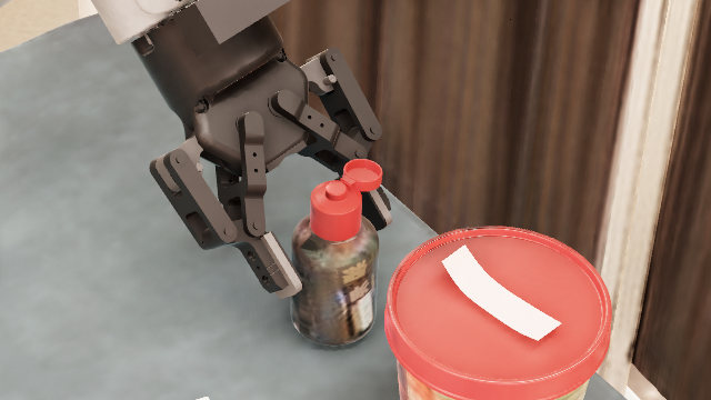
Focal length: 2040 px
Q1. Between pixel x=653, y=269 and pixel x=168, y=392, what's closest to the camera?
A1. pixel x=168, y=392

Q2. Give me the depth of the dark bottle at x=331, y=248. I need it in centimetres. Round it. Leave out the unit.
A2. 114

Q3. Pixel x=661, y=313 is further than pixel x=163, y=170 by how much, in centimetres? Round it. Leave out the unit.
A3. 76

Q4. How far do you reckon the dark bottle at x=331, y=248 is from the white strip at x=481, y=282, in centimetres? Round it. Leave out the unit.
A4. 12

Q5. How much distance lies between pixel x=653, y=269 and pixel x=661, y=313, point to point, in centimetres? Round it. Leave out the unit.
A5. 4

Q6. What's the distance to the white strip at x=481, y=282 from the camera position, in centimetres? Round it. Leave out the unit.
A6. 104

Q7. For this image, determine the depth of pixel x=217, y=5. I need it in centimetres. Round it. Leave out the unit.
A7. 106

Q8. Quick one: depth of pixel x=381, y=217, in centimetres? Round it. Leave out the unit.
A8. 117

